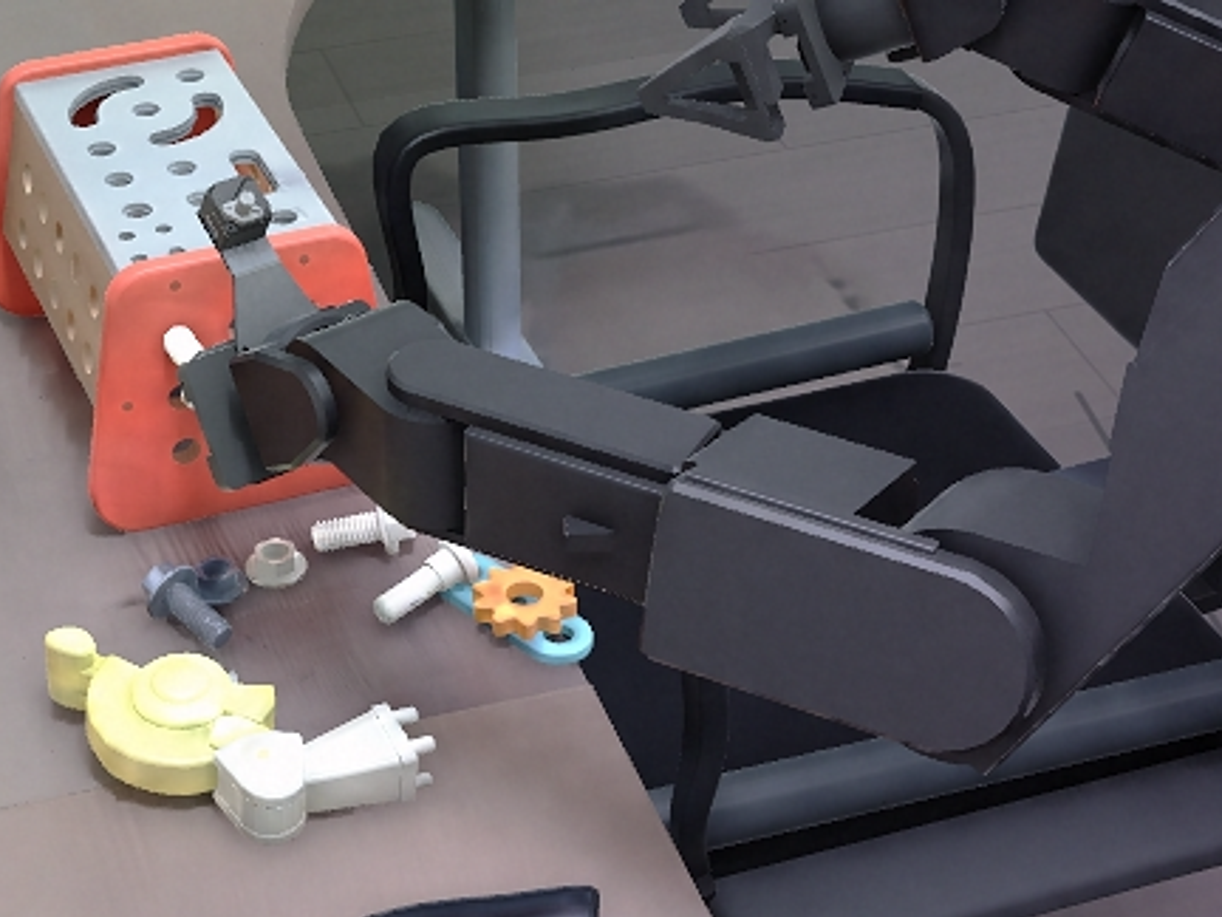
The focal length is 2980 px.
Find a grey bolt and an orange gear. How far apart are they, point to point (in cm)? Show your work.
Grey bolt: pixel (176, 592), depth ≈ 152.8 cm
Orange gear: pixel (536, 615), depth ≈ 151.5 cm
Difference across the image ≈ 18.5 cm
Depth difference = 152.8 - 151.5 = 1.3 cm
Straight-line distance = √(difference across the image² + depth difference²) = √(18.5² + 1.3²) = 18.5 cm
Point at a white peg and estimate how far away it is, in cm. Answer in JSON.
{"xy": [459, 558], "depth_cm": 153.7}
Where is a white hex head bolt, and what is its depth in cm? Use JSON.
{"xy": [346, 530], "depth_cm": 157.7}
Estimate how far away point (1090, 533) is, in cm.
117.9
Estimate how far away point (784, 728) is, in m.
1.847
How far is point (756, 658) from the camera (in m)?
1.206
